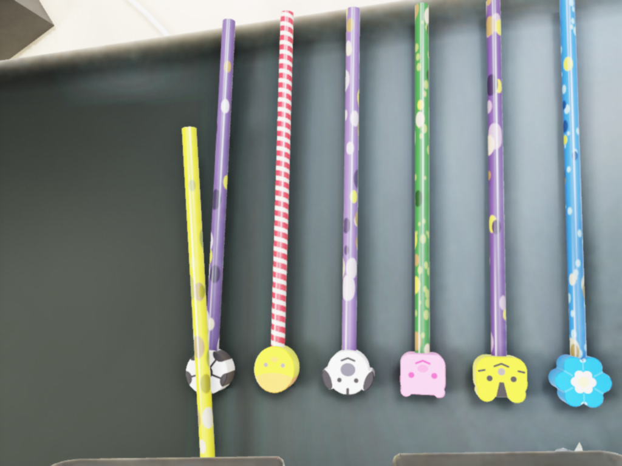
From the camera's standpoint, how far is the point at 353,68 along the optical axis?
299mm

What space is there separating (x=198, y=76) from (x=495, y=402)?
0.23 meters

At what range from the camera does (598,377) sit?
0.26 m

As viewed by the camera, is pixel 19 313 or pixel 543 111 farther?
pixel 19 313

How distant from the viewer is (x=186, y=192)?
0.934 feet

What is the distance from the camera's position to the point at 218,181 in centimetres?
30.3

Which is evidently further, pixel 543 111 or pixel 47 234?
pixel 47 234

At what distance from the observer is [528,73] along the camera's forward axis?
29.7 centimetres

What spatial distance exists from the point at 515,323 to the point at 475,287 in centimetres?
2.5

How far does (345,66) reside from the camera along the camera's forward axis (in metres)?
0.30

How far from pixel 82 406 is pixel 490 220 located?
23.0cm

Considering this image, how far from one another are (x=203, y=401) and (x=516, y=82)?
0.723 ft

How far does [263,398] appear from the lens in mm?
298

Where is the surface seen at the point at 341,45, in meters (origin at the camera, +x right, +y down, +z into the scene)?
(0.016, -0.101, 0.317)

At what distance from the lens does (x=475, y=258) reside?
0.29 m

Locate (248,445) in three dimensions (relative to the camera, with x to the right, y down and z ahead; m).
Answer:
(-0.032, 0.107, 0.296)

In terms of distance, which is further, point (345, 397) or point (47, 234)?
point (47, 234)
